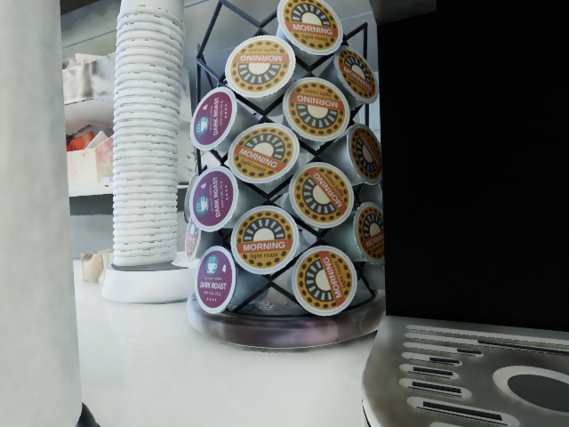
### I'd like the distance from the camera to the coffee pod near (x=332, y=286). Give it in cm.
Depth: 23.1 centimetres.

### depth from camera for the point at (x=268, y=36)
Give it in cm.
Looks like 23.7 centimetres.

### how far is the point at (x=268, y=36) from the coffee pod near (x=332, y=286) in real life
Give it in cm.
Roughly 18.9 centimetres.

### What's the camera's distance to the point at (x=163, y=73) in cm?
Around 39.3 centimetres.

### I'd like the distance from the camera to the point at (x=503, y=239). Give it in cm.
Somewhere near 15.4 centimetres.

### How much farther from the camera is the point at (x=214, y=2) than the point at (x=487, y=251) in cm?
Approximately 47.9 centimetres.

